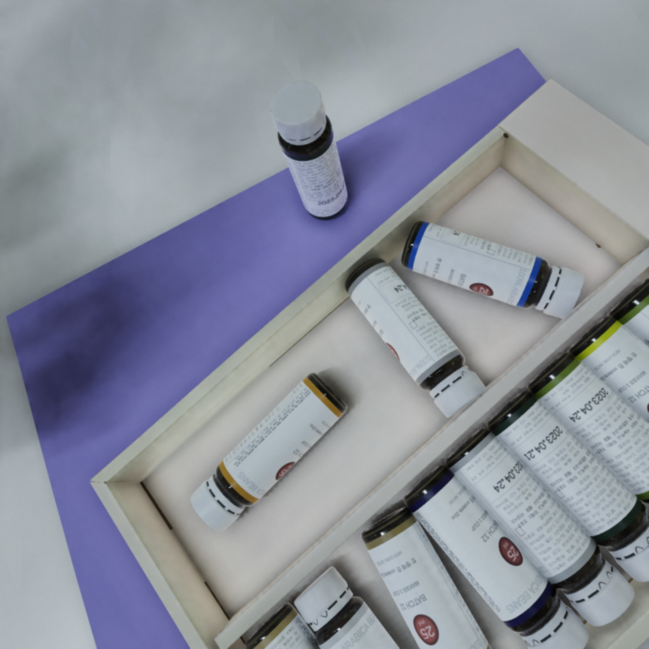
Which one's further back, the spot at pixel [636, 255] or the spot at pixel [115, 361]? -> The spot at pixel [115, 361].
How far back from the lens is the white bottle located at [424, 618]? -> Around 0.184 m.
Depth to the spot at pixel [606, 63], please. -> Around 0.266 m.
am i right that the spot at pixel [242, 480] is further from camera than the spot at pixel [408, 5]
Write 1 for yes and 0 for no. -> 0
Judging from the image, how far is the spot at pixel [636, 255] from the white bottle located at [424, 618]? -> Around 0.177 m.
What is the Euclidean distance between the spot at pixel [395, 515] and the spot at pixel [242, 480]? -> Around 0.066 m.
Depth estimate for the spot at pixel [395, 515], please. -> Around 0.198 m.
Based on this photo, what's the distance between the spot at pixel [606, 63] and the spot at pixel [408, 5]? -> Around 0.119 m.
